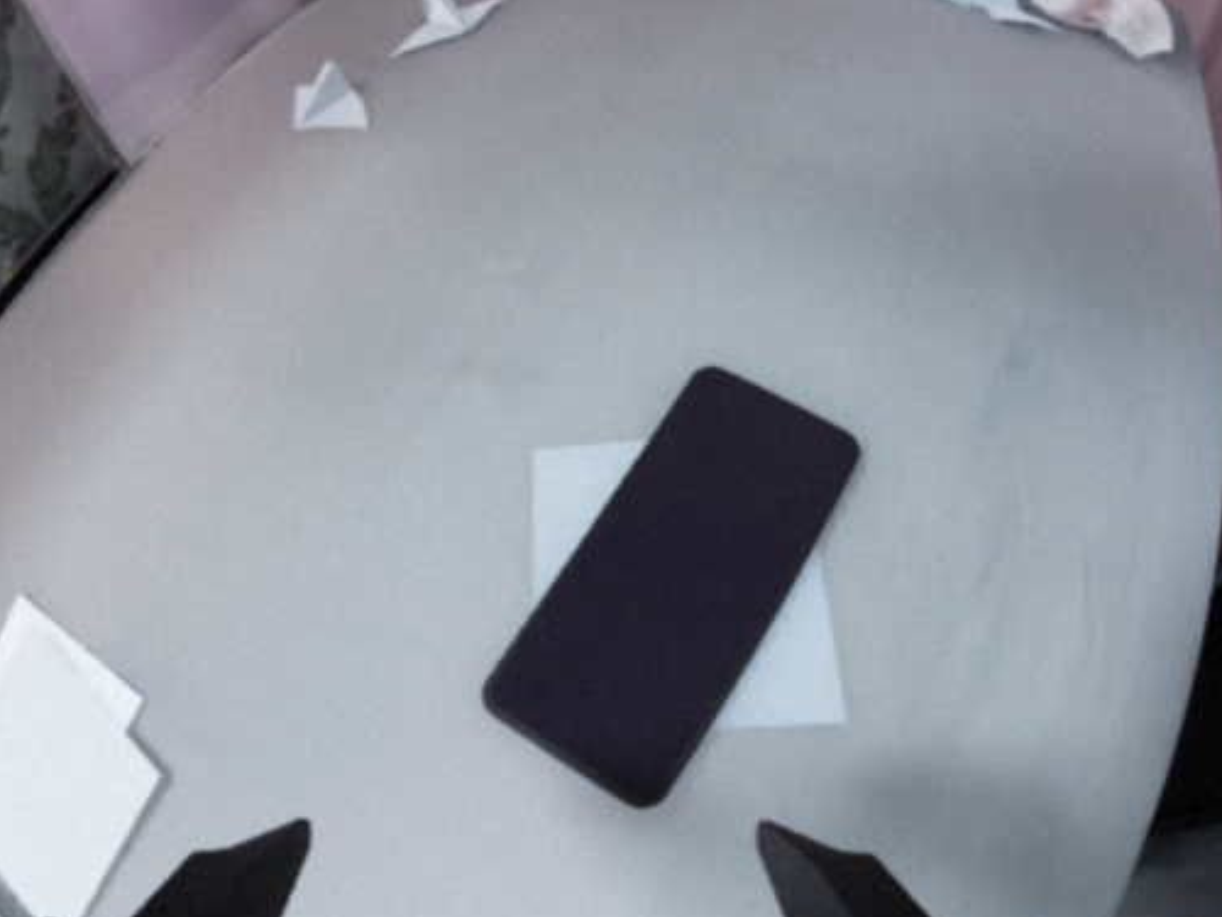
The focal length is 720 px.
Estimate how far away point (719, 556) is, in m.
0.233
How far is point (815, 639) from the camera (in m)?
0.226
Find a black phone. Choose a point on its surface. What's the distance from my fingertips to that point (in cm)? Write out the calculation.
Where the fingertips would meet: at (533, 818), depth: about 15.7 cm
Black phone: at (705, 497), depth: about 24.1 cm
Forward = object depth - fingertip depth = 24.1 - 15.7 = 8.4 cm
Right of the fingertips: about 5.8 cm
Down from the fingertips: about -7.9 cm
Total distance = sqrt(forward^2 + right^2 + down^2) = sqrt(8.4^2 + 5.8^2 + (-7.9)^2) = 12.9 cm
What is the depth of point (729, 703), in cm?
22.3
